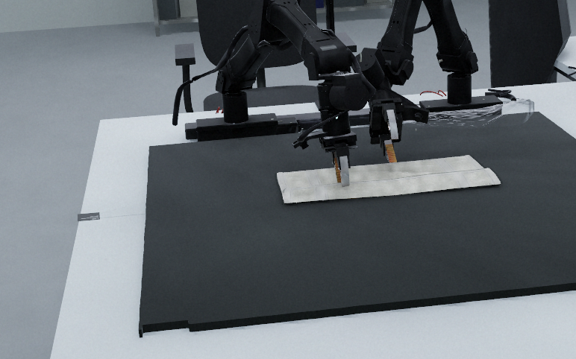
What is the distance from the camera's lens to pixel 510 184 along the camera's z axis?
215.1 centimetres

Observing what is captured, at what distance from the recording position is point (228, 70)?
2516 millimetres

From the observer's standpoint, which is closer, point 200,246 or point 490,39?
point 200,246

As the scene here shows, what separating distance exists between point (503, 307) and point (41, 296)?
2.247m

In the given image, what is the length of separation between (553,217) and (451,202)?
207mm

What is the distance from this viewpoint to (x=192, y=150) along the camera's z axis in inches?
98.84

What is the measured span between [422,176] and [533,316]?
0.615m

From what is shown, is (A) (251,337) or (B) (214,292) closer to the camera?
(A) (251,337)

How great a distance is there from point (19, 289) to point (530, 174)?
205.7cm

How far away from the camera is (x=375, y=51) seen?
226.4 cm

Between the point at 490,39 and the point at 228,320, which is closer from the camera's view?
the point at 228,320

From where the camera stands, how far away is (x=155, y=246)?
1.942 meters

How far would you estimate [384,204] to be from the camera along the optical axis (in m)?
2.082

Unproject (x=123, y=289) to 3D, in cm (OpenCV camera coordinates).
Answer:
(-28.1, 18.8, 180.4)

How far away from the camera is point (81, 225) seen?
2112 millimetres

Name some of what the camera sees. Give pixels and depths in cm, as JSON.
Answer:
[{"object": "towel", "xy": [428, 172], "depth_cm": 222.0}, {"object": "clear plastic bag", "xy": [499, 115], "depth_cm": 255.1}]

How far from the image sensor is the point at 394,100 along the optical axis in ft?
7.325

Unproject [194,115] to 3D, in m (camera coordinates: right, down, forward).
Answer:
(-0.254, -0.175, 2.869)
